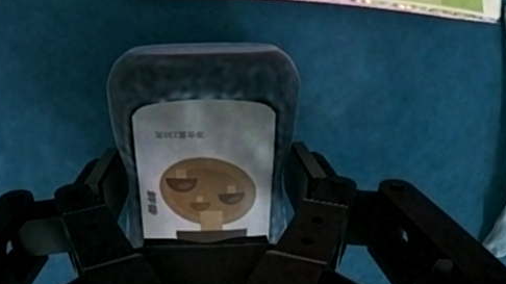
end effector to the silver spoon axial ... 1.0 cm
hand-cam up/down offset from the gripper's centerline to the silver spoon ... 7.1 cm down
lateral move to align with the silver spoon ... 20.3 cm to the right
